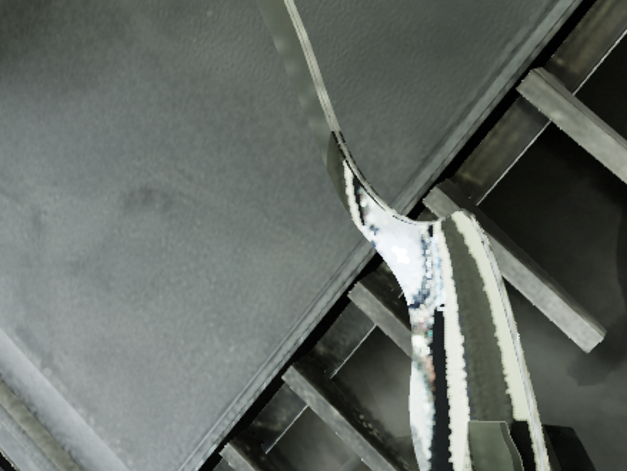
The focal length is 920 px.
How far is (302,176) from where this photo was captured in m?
0.398

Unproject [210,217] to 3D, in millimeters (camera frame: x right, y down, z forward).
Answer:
(-48, -8, 429)

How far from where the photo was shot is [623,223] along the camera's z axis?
383 millimetres

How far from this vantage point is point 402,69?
36.3 centimetres

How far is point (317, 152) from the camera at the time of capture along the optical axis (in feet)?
1.284

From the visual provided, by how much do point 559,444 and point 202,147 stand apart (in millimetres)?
293

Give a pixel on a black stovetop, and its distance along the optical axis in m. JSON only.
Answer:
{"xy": [619, 14], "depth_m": 0.330}

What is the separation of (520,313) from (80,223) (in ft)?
0.731

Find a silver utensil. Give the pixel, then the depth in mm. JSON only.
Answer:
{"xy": [469, 317], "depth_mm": 182}

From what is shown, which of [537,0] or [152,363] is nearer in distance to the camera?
[537,0]

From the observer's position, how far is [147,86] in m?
0.426

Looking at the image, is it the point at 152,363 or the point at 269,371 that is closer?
the point at 269,371

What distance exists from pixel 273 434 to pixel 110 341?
0.098 metres

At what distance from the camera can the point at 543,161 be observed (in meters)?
0.393

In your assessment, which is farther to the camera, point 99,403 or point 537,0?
point 99,403

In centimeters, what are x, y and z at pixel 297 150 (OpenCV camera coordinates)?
(-0.7, -3.7, 39.6)

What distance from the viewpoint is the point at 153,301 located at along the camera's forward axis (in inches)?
18.11

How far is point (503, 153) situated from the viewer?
36.6 cm

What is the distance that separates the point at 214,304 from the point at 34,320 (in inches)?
4.89
